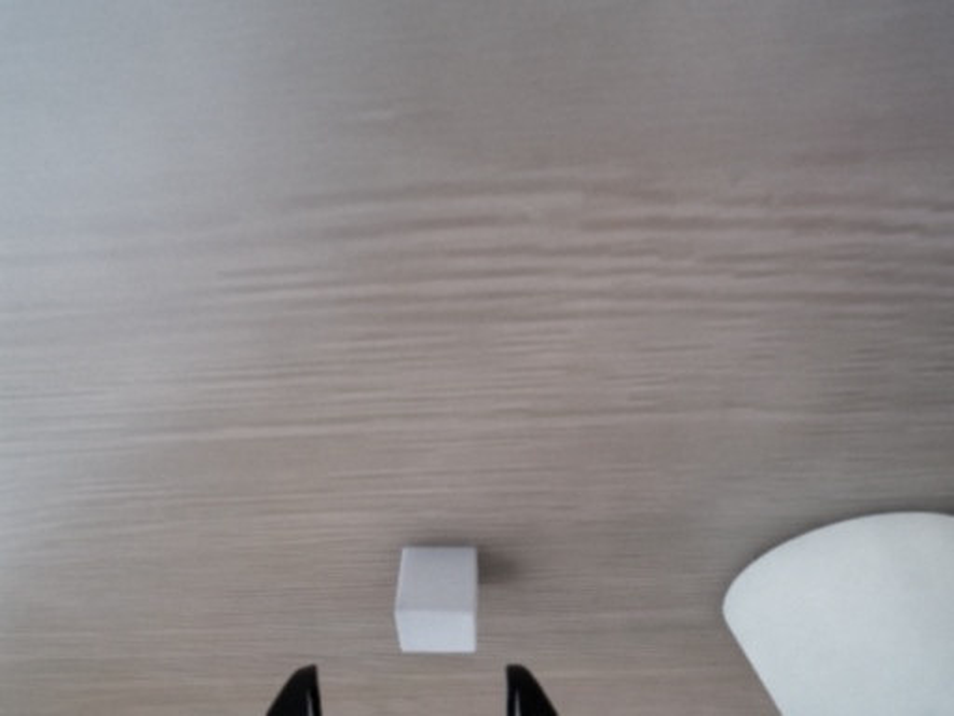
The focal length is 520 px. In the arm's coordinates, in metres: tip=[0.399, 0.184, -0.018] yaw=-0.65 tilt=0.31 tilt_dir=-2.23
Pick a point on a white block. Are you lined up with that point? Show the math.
White block: at (448, 614)
Going straight down, the gripper lands at: (439, 627)
Gap right in the picture: about 0.003 m
Gap up in the picture: about 0.006 m
Picture right, in the arm's axes = (cos(yaw), sin(yaw)) = (cos(-0.65), sin(-0.65)) = (0.796, -0.605)
Picture up, in the arm's axes = (-sin(yaw), cos(yaw)) = (0.605, 0.796)
Move = gap right * picture right + gap up * picture up = 0.003 * (0.796, -0.605) + 0.006 * (0.605, 0.796) = (0.006, 0.003) m
Target = tip + move = (0.399, 0.184) + (0.006, 0.003) = (0.405, 0.187) m
Length of the move = sqrt(0.006^2 + 0.003^2) = 0.007 m
Lined up (within 0.02 m)? 0.007 < 0.02, so yes
